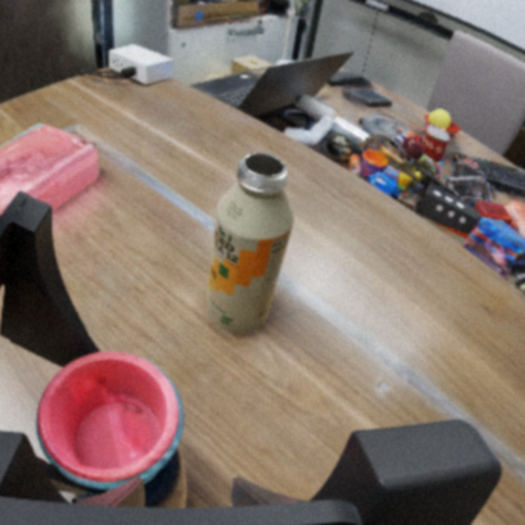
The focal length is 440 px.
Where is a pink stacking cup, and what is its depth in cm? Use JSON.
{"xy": [112, 400], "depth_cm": 25.3}
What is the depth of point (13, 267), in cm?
19.3
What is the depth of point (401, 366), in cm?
42.4
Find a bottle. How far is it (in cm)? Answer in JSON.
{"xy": [257, 189], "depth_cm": 31.8}
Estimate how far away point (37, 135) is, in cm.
57.2
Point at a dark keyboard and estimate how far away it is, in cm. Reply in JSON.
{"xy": [510, 176], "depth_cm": 91.5}
